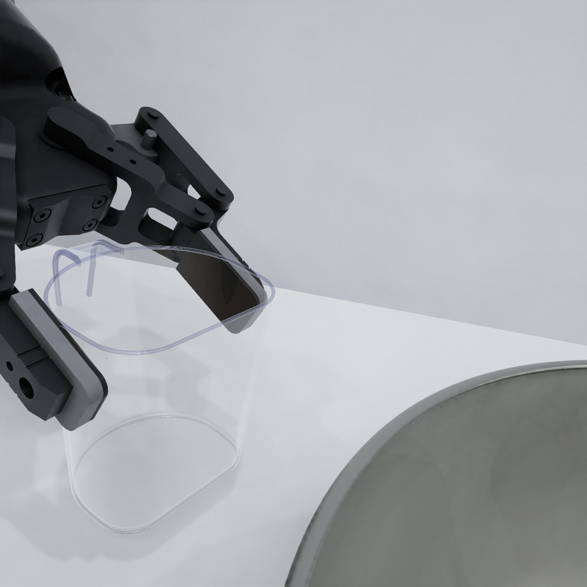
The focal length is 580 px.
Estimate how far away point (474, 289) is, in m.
0.38
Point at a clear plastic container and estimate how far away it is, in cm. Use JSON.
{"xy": [152, 445], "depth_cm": 17.6}
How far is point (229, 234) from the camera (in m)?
0.39
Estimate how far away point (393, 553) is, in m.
0.15
